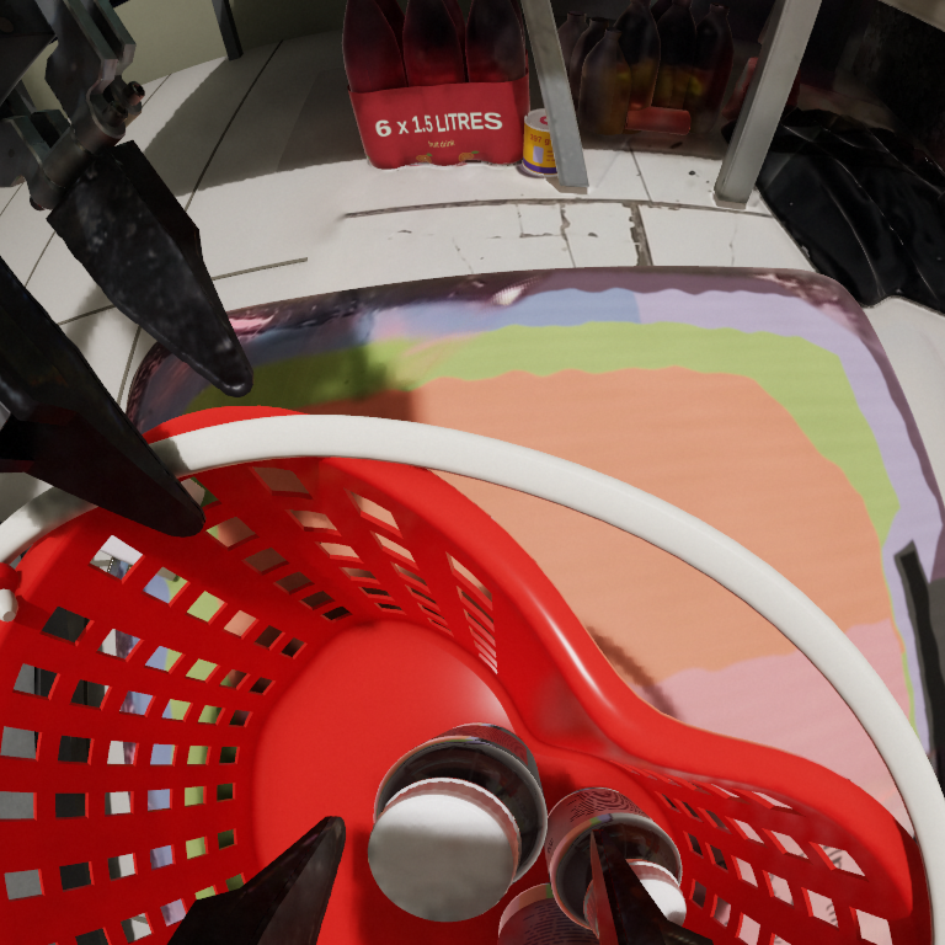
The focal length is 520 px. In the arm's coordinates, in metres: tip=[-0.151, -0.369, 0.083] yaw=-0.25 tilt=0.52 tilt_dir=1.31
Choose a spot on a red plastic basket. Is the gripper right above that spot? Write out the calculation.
Red plastic basket: at (303, 753)
Going straight down, the gripper lands at: (474, 810)
Gap right in the image ≈ -0.072 m
Gap up in the image ≈ -0.001 m
Image right, in the arm's axes = (cos(yaw), sin(yaw)) = (cos(-0.25), sin(-0.25)) = (0.969, -0.247)
Image up, in the arm's axes = (-sin(yaw), cos(yaw)) = (0.247, 0.969)
Move = gap right × image right + gap up × image up = -0.072 × (0.969, -0.247) + (-0.001) × (0.247, 0.969) = (-0.070, 0.017) m
Goal = tip + move = (-0.151, -0.369) + (-0.070, 0.017) = (-0.221, -0.352) m
Distance to move = √((-0.070)² + 0.017²) = 0.072 m
Lined up (within 0.02 m)? 0.072 ≥ 0.02, so no
